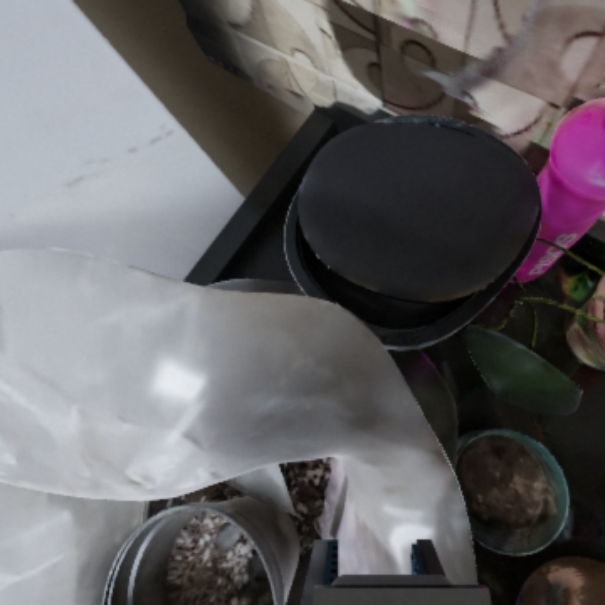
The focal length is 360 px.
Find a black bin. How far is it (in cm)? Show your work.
Location: (365, 234)
Endpoints: (314, 158), (505, 285)
Apparent size = sqrt((505 - 314)**2 + (285 - 158)**2) = 229 px
Physical size ~ 16.8 cm
Depth = focal length * physical size / apparent size = 360 * 16.8 / 229 = 26.4 cm
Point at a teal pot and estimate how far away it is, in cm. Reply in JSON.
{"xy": [545, 521], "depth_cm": 29.7}
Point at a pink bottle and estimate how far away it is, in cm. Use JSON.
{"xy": [577, 150], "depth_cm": 21.7}
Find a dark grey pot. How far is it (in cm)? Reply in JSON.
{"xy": [135, 575], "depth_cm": 22.4}
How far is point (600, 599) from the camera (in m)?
0.256
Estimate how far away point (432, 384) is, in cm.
31.2
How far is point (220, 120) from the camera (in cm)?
89.3
